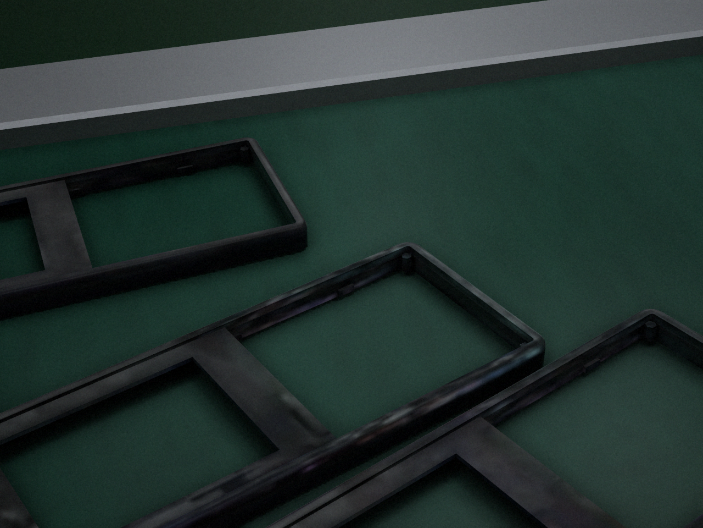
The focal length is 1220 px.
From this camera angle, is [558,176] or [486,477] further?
[558,176]

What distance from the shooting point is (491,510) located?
23.7 centimetres

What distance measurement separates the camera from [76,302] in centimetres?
29.7

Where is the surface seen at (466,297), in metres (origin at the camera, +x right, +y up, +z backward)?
(0.027, -0.008, -0.286)

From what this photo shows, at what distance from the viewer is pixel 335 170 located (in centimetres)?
34.4

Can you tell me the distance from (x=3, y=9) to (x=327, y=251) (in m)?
0.210

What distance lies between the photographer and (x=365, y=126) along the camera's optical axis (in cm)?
36.5

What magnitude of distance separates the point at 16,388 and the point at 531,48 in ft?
0.650

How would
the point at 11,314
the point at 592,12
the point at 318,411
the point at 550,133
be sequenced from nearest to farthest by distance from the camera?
the point at 318,411
the point at 11,314
the point at 550,133
the point at 592,12

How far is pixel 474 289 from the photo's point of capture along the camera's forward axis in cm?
28.4

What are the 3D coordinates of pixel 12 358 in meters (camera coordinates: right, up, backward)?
(-0.078, -0.022, -0.280)

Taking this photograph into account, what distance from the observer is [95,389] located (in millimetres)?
260

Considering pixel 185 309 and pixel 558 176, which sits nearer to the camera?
pixel 185 309

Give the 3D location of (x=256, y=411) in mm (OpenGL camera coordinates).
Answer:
(-20, -30, -253)

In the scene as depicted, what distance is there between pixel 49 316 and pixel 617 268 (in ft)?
0.454

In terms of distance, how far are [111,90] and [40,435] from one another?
144 millimetres

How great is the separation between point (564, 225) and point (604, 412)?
72 millimetres

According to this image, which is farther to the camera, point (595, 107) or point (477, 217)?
point (595, 107)

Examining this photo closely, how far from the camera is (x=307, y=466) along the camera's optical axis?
0.239 meters

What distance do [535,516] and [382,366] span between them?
0.059 metres

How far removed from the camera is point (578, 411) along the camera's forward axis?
0.259 m

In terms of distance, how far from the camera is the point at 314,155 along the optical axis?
0.351 metres

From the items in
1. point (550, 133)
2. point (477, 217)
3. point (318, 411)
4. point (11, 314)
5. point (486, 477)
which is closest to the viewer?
point (486, 477)
